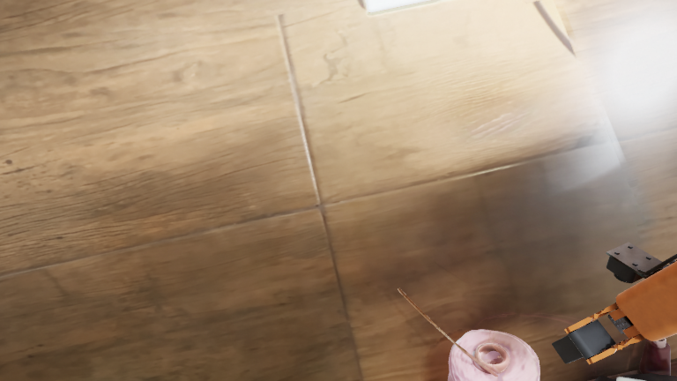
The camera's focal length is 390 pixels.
[request] What's the as-the-crow-flies distance from the surface at (647, 348) to the dark maroon tapered container near (653, 364)?
A) 3.7 cm B) 2.4 cm C) 5.6 cm
[reply] B) 2.4 cm
[request] What's the as-the-crow-flies distance from the surface at (495, 357) to the surface at (666, 347)?
A) 65.5 cm B) 30.8 cm C) 45.0 cm
[reply] B) 30.8 cm
[request] What's the as-the-crow-flies distance from the surface at (665, 347) to the surface at (640, 324)?
A) 40.7 cm B) 73.1 cm
[reply] A) 40.7 cm
[request] What's the as-the-crow-flies distance from the surface at (658, 338) to the surface at (621, 308)?
A) 1.6 cm B) 0.9 cm C) 2.9 cm
[reply] C) 2.9 cm
